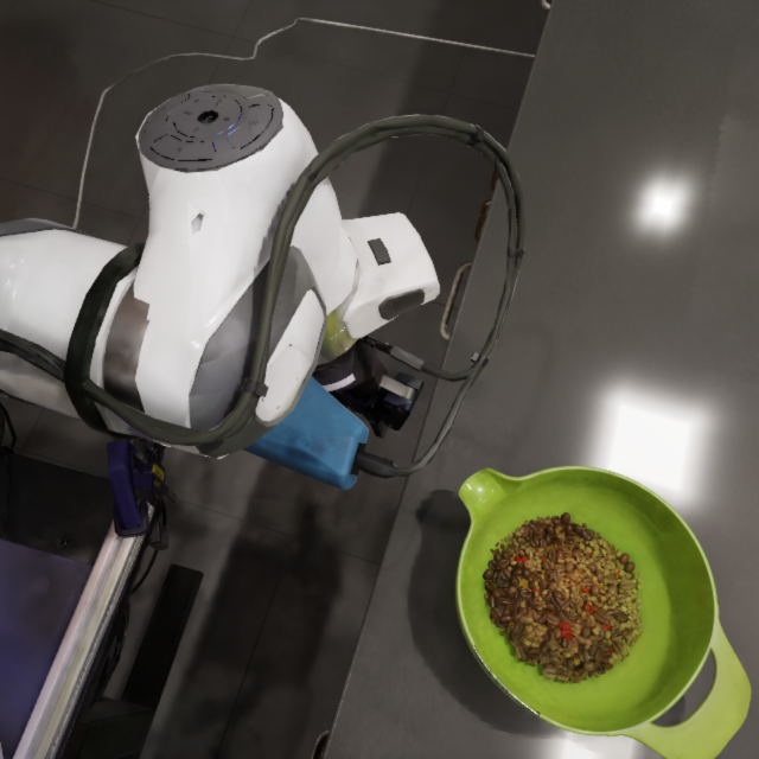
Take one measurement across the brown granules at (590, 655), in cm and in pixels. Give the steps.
Real span ≈ 3.6 cm
Edge pixels: (570, 669), (608, 643)
Span in the image = √((608 − 570)² + (669 − 643)²) = 46 px
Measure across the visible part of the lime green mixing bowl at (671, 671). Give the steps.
Real span ≈ 18.9 cm
Edge pixels: (603, 469), (603, 736)
Span in the image = 736 − 469 = 267 px
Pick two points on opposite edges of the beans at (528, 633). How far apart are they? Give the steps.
Real span ≈ 2.9 cm
Edge pixels: (511, 646), (541, 625)
Span in the image = √((541 − 511)² + (646 − 625)²) = 37 px
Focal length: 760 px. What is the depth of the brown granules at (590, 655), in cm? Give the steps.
Depth = focal length × real span ÷ span in the image = 760 × 3.6 ÷ 46 = 59.5 cm
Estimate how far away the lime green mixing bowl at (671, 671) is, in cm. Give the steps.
Depth = focal length × real span ÷ span in the image = 760 × 18.9 ÷ 267 = 53.8 cm
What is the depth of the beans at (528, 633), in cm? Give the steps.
Depth = focal length × real span ÷ span in the image = 760 × 2.9 ÷ 37 = 59.6 cm
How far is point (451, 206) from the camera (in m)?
1.859
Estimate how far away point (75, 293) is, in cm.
36.1
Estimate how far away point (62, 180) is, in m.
1.862
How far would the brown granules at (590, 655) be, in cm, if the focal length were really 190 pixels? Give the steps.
Depth = focal length × real span ÷ span in the image = 190 × 3.6 ÷ 46 = 14.9 cm
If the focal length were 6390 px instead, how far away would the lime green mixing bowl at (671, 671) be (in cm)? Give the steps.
Depth = focal length × real span ÷ span in the image = 6390 × 18.9 ÷ 267 = 452.3 cm
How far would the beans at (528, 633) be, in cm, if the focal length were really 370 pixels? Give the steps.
Depth = focal length × real span ÷ span in the image = 370 × 2.9 ÷ 37 = 29.0 cm
